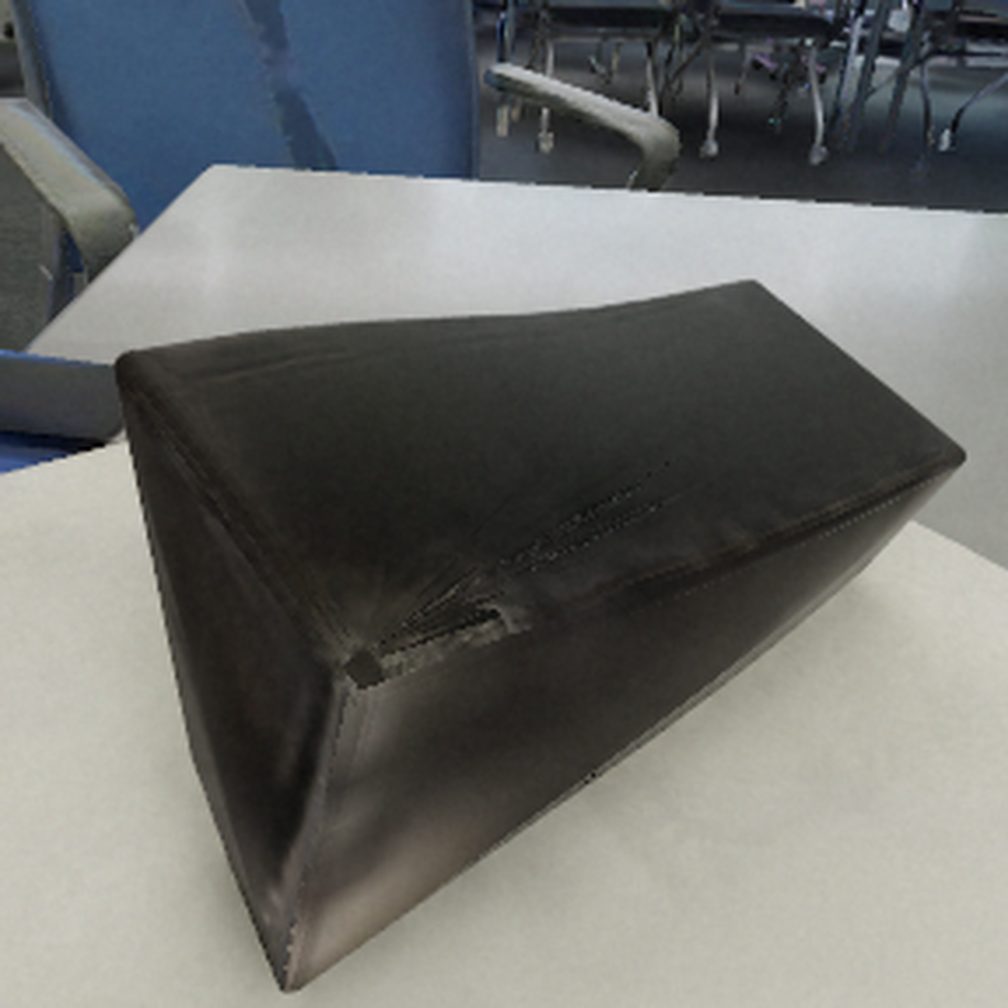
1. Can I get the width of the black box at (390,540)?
roughly 6.7 centimeters
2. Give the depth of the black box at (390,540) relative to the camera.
Approximately 10.4 centimeters.
